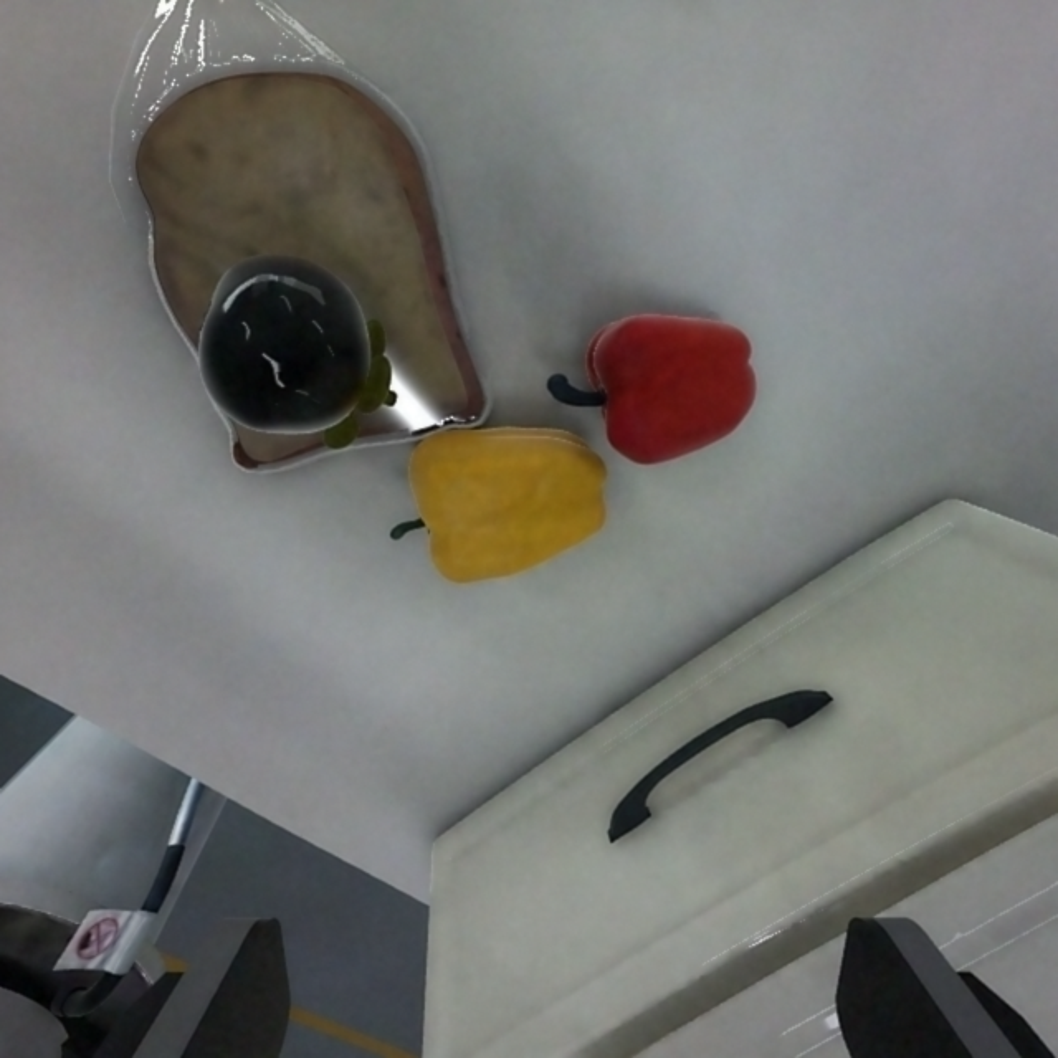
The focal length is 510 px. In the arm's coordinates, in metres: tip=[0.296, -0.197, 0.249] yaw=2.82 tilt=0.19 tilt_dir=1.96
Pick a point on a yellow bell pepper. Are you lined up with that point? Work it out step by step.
Yellow bell pepper: at (524, 473)
Where the gripper would land: (495, 542)
Offset right in the image: about 0.014 m
Offset up in the image: about 0.029 m
Image right, in the arm's axes = (cos(yaw), sin(yaw)) = (cos(2.82), sin(2.82)) = (-0.949, 0.316)
Image up, in the arm's axes = (-sin(yaw), cos(yaw)) = (-0.316, -0.949)
Move = offset right * image right + offset up * image up = 0.014 * (-0.949, 0.316) + 0.029 * (-0.316, -0.949) = (-0.022, -0.023) m
Target = tip + move = (0.296, -0.197) + (-0.022, -0.023) = (0.274, -0.220) m
Distance to move = sqrt((-0.022)^2 + (-0.023)^2) = 0.032 m
Lined up (within 0.02 m)? 0.032 >= 0.02, so no
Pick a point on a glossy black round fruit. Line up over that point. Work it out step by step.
Glossy black round fruit: at (303, 376)
Where the gripper would land: (495, 542)
Offset right in the image: about -0.064 m
Offset up in the image: about 0.070 m
Image right, in the arm's axes = (cos(yaw), sin(yaw)) = (cos(2.82), sin(2.82)) = (-0.949, 0.316)
Image up, in the arm's axes = (-sin(yaw), cos(yaw)) = (-0.316, -0.949)
Move = offset right * image right + offset up * image up = -0.064 * (-0.949, 0.316) + 0.070 * (-0.316, -0.949) = (0.039, -0.087) m
Target = tip + move = (0.296, -0.197) + (0.039, -0.087) = (0.335, -0.284) m
Distance to move = sqrt(0.039^2 + (-0.087)^2) = 0.095 m
Lined up to begin with (within 0.02 m)? 0.095 >= 0.02, so no
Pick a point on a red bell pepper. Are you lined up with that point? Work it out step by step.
Red bell pepper: at (676, 369)
Where the gripper would land: (495, 542)
Offset right in the image: about 0.074 m
Offset up in the image: about 0.070 m
Image right, in the arm's axes = (cos(yaw), sin(yaw)) = (cos(2.82), sin(2.82)) = (-0.949, 0.316)
Image up, in the arm's axes = (-sin(yaw), cos(yaw)) = (-0.316, -0.949)
Move = offset right * image right + offset up * image up = 0.074 * (-0.949, 0.316) + 0.070 * (-0.316, -0.949) = (-0.092, -0.043) m
Target = tip + move = (0.296, -0.197) + (-0.092, -0.043) = (0.204, -0.240) m
Distance to move = sqrt((-0.092)^2 + (-0.043)^2) = 0.102 m
Lined up (within 0.02 m)? 0.102 >= 0.02, so no
